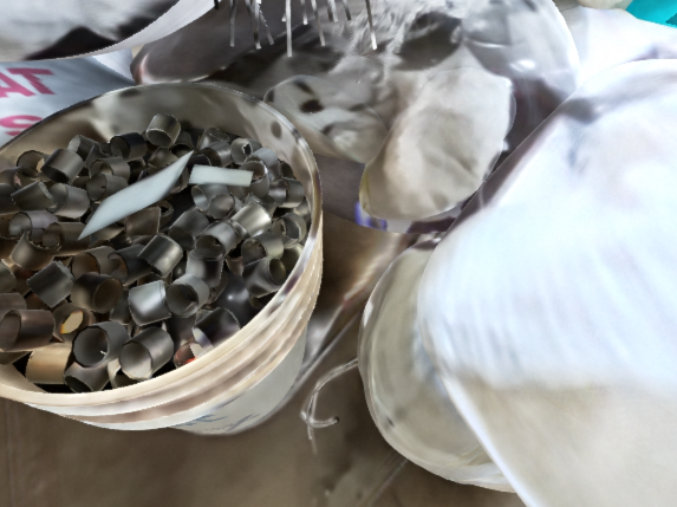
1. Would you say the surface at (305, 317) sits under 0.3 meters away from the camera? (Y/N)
N
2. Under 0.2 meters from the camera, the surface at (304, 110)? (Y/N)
N
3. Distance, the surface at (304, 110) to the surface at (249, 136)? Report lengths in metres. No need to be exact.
0.07
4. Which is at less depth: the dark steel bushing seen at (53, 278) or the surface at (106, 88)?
dark steel bushing seen at (53, 278)
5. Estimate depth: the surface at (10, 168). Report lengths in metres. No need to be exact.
0.32
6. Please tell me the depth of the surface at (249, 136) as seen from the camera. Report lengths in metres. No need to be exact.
0.40
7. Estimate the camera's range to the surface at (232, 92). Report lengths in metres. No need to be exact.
0.36
